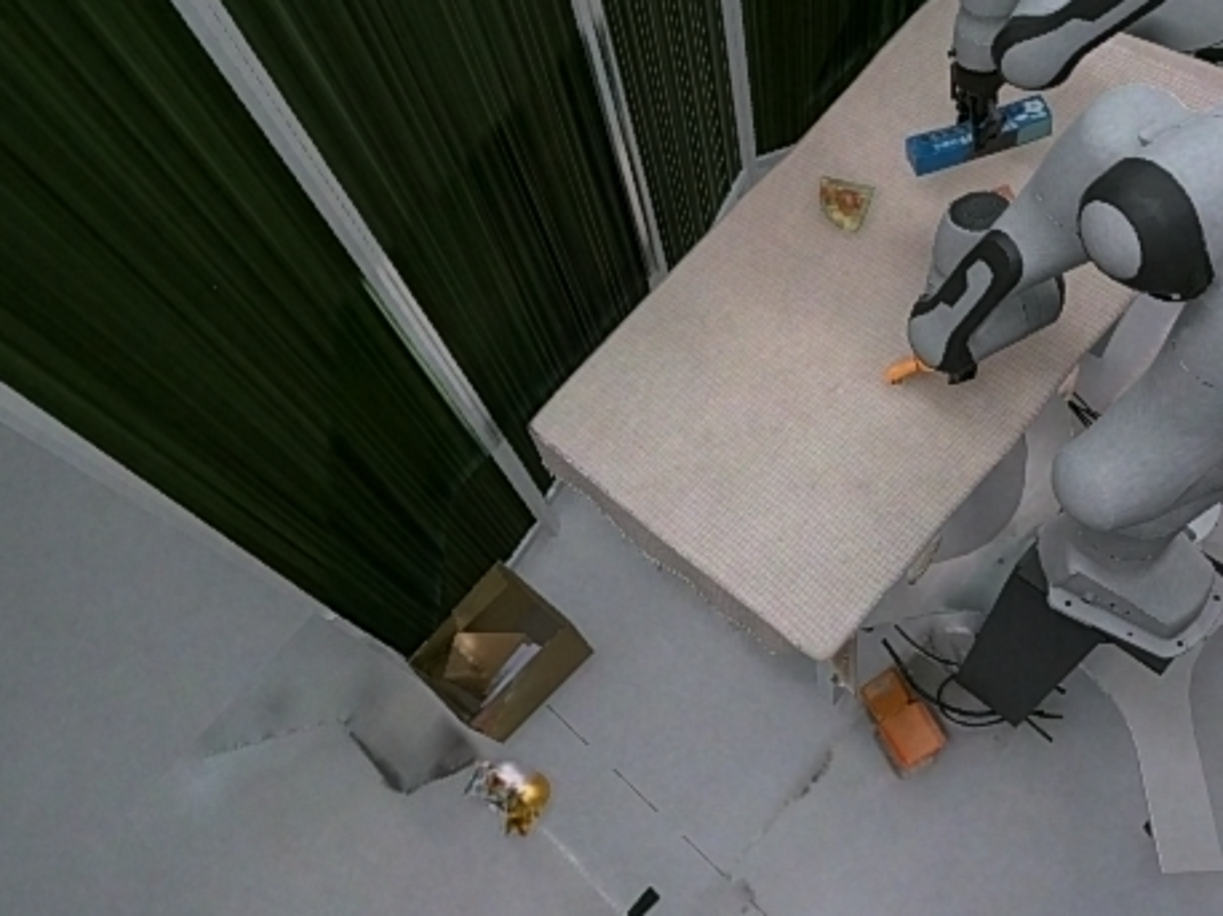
Question: I'm about to grab the carton. How wide is it? Give it in meters. Return JSON.
Answer: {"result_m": 0.3}

Question: i need the depth for the blue snack package
Give it in meters. Return JSON.
Answer: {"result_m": 1.4}

